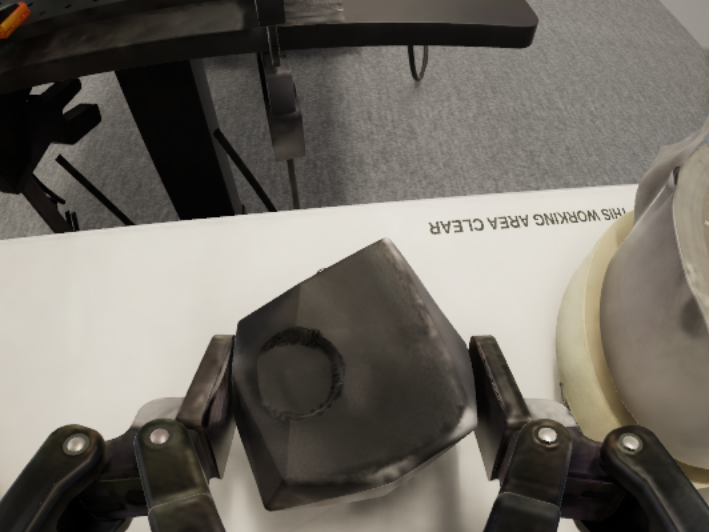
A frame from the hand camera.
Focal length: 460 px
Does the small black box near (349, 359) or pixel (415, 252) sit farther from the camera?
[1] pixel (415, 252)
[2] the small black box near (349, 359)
1
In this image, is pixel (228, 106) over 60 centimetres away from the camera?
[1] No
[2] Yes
2
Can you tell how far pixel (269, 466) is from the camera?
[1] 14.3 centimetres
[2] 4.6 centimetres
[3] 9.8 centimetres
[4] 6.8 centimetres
3
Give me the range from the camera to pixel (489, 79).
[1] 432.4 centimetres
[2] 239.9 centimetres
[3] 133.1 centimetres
3
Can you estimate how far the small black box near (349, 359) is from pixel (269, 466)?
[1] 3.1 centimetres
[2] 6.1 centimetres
1
